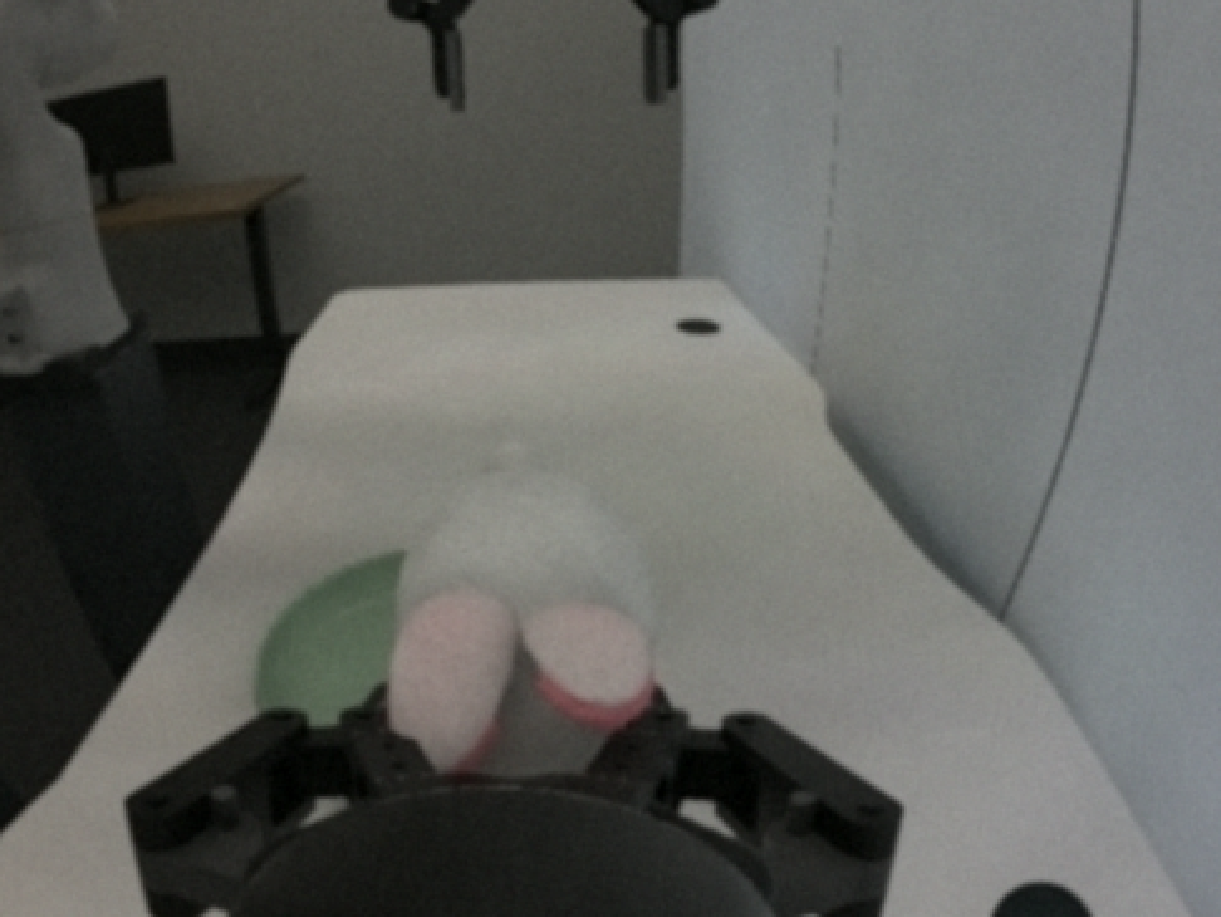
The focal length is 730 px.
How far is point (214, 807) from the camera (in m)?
0.107
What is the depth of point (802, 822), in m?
0.107
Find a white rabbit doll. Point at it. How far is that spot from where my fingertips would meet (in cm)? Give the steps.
Where the fingertips would meet: at (518, 704), depth ~ 19.4 cm
White rabbit doll: at (503, 669), depth ~ 14.6 cm
Forward = object depth - fingertip depth = 14.6 - 19.4 = -4.8 cm
Right of the fingertips ~ -0.2 cm
Down from the fingertips ~ -3.0 cm
Distance = sqrt(forward**2 + right**2 + down**2) = sqrt((-4.8)**2 + (-0.2)**2 + (-3.0)**2) = 5.7 cm
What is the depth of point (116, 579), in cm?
75.8
